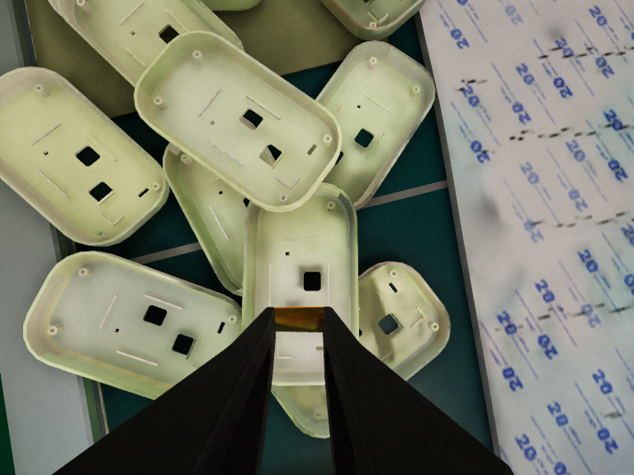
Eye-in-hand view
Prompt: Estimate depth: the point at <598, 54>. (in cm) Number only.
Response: 17

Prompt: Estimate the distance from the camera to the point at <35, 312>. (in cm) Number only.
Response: 13

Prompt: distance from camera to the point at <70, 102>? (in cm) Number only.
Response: 15

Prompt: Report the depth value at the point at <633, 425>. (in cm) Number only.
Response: 15

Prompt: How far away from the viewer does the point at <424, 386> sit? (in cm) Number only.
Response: 16

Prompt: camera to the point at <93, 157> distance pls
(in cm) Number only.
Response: 16

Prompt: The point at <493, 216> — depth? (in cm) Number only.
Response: 16

